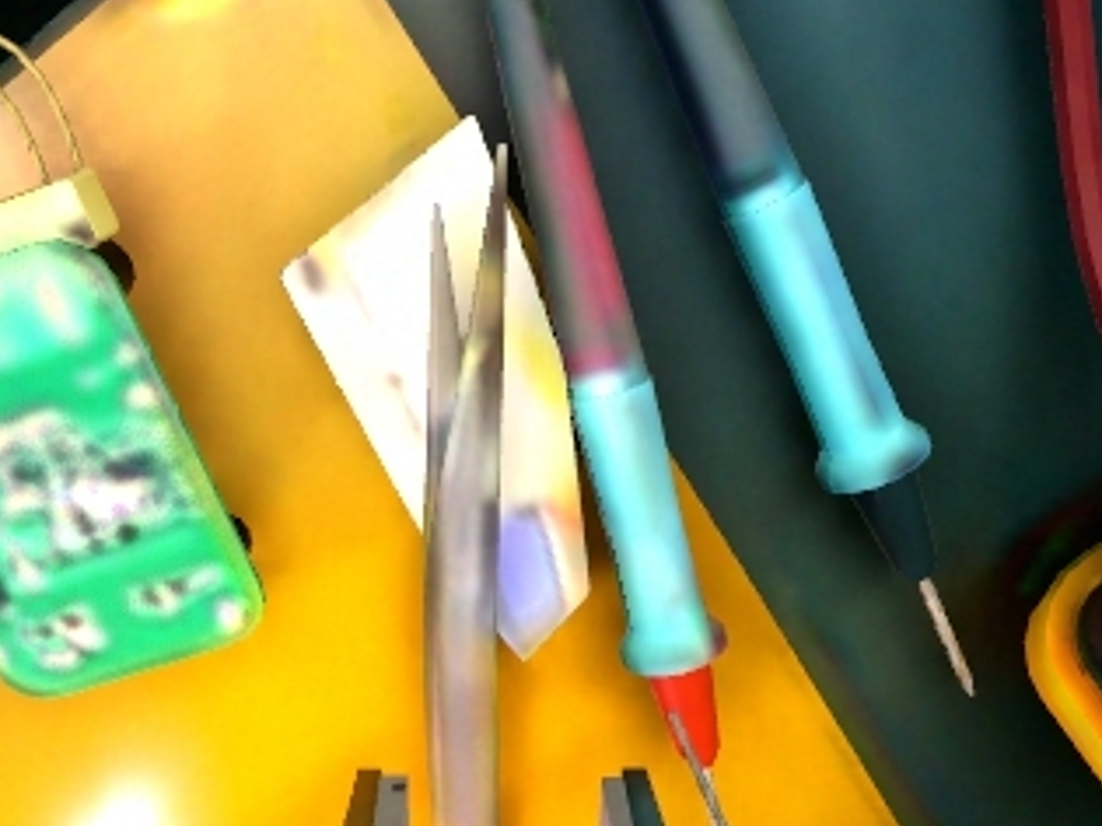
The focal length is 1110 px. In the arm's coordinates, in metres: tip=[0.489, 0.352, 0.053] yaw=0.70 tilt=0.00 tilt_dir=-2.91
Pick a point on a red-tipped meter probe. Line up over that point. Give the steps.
Red-tipped meter probe: pixel (652, 642)
Going straight down, the gripper lands at: (499, 719)
Gap right in the image: about 0.022 m
Gap up in the image: about 0.020 m
Image right, in the arm's axes = (cos(yaw), sin(yaw)) = (cos(0.70), sin(0.70)) = (0.765, 0.644)
Image up, in the arm's axes = (-sin(yaw), cos(yaw)) = (-0.644, 0.765)
Move = gap right * image right + gap up * image up = 0.022 * (0.765, 0.644) + 0.020 * (-0.644, 0.765) = (0.004, 0.029) m
New position = tip + move = (0.489, 0.352) + (0.004, 0.029) = (0.493, 0.381) m
Distance to move = sqrt(0.004^2 + 0.029^2) = 0.029 m
Lined up before the move (within 0.02 m)? 0.029 >= 0.02, so no
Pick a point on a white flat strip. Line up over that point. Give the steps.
White flat strip: pixel (358, 334)
Going straight down, the gripper lands at: (499, 719)
Gap right in the image: about -0.021 m
Gap up in the image: about 0.065 m
Image right, in the arm's axes = (cos(yaw), sin(yaw)) = (cos(0.70), sin(0.70)) = (0.765, 0.644)
Image up, in the arm's axes = (-sin(yaw), cos(yaw)) = (-0.644, 0.765)
Move = gap right * image right + gap up * image up = -0.021 * (0.765, 0.644) + 0.065 * (-0.644, 0.765) = (-0.058, 0.036) m
New position = tip + move = (0.489, 0.352) + (-0.058, 0.036) = (0.431, 0.388) m
Distance to move = sqrt((-0.058)^2 + 0.036^2) = 0.068 m
Lined up before the move (within 0.02 m)? 0.068 >= 0.02, so no
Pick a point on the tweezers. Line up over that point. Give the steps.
Tweezers: pixel (470, 481)
Going straight down, the gripper lands at: (499, 719)
Gap right in the image: about -0.005 m
Gap up in the image: about 0.044 m
Image right, in the arm's axes = (cos(yaw), sin(yaw)) = (cos(0.70), sin(0.70)) = (0.765, 0.644)
Image up, in the arm's axes = (-sin(yaw), cos(yaw)) = (-0.644, 0.765)
Move = gap right * image right + gap up * image up = -0.005 * (0.765, 0.644) + 0.044 * (-0.644, 0.765) = (-0.032, 0.030) m
New position = tip + move = (0.489, 0.352) + (-0.032, 0.030) = (0.457, 0.382) m
Distance to move = sqrt((-0.032)^2 + 0.030^2) = 0.044 m
Lined up before the move (within 0.02 m)? 0.044 >= 0.02, so no
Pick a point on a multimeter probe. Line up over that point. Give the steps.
Multimeter probe: pixel (795, 309)
Going straight down, the gripper lands at: (499, 719)
Gap right in the image: about 0.040 m
Gap up in the image: about 0.069 m
Image right, in the arm's axes = (cos(yaw), sin(yaw)) = (cos(0.70), sin(0.70)) = (0.765, 0.644)
Image up, in the arm's axes = (-sin(yaw), cos(yaw)) = (-0.644, 0.765)
Move = gap right * image right + gap up * image up = 0.040 * (0.765, 0.644) + 0.069 * (-0.644, 0.765) = (-0.014, 0.079) m
New position = tip + move = (0.489, 0.352) + (-0.014, 0.079) = (0.475, 0.431) m
Distance to move = sqrt((-0.014)^2 + 0.079^2) = 0.080 m
Lined up before the move (within 0.02 m)? 0.080 >= 0.02, so no
